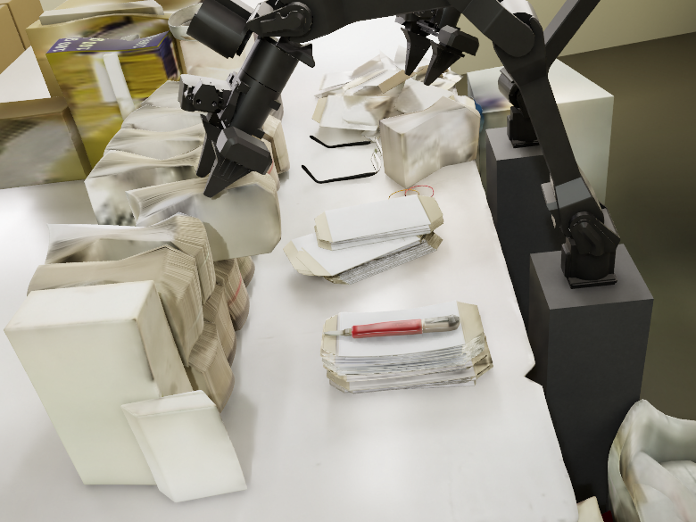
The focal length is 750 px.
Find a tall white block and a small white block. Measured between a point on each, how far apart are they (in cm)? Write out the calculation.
Tall white block: pixel (85, 342), depth ≈ 73.9 cm
Small white block: pixel (201, 467), depth ≈ 80.6 cm
Offset across the image ≈ 16.9 cm
Depth offset = 80.6 - 73.9 = 6.7 cm
Straight-line distance = √(offset across the image² + depth offset²) = √(16.9² + 6.7²) = 18.2 cm
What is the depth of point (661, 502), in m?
1.116
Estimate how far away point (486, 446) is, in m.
0.846
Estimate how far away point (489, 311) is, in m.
1.038
